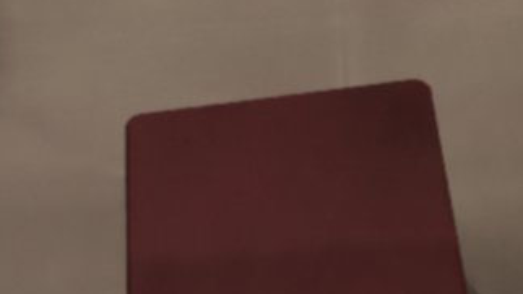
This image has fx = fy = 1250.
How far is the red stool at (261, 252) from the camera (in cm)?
101.5
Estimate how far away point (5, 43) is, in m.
1.803
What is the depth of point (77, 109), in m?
1.717
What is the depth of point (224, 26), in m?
1.760
